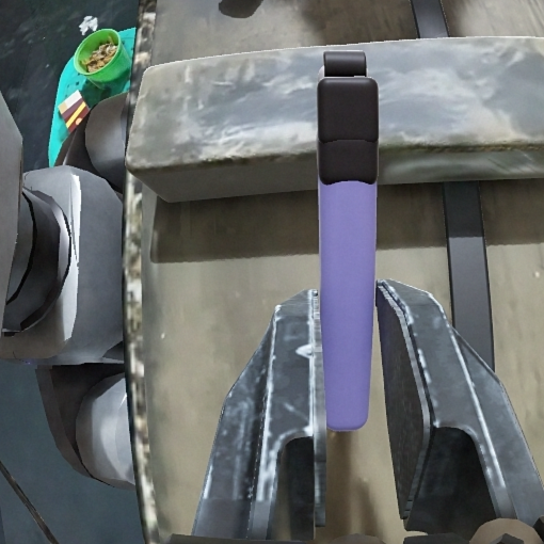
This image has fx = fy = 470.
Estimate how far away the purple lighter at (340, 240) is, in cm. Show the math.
Physical size ≈ 1.1 cm
Endpoints: (318, 240), (375, 240)
Size in pixels = 375 - 318 = 57 px
Depth = focal length × physical size / size in pixels = 470 × 1.1 / 57 = 9.1 cm
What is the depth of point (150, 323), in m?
0.197
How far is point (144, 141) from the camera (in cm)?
17.5
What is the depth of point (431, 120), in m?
0.157
